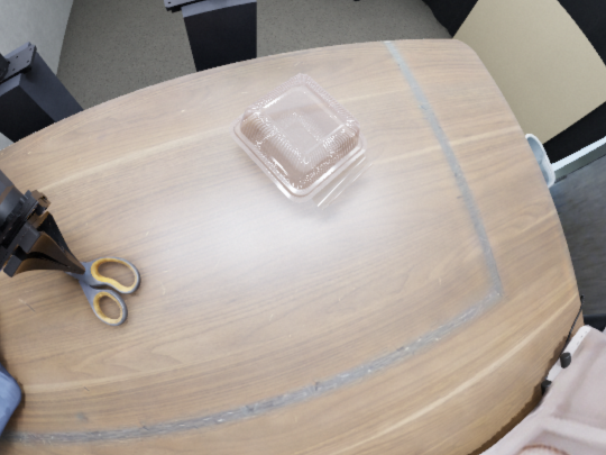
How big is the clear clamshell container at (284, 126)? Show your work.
Physical size ≈ 14.1 cm
Opposite edges: (263, 95), (348, 187)
Apparent size = √((348 - 263)² + (187 - 95)²) = 125 px
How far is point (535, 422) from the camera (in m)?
0.247
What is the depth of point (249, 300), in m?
0.341
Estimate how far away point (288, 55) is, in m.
0.444
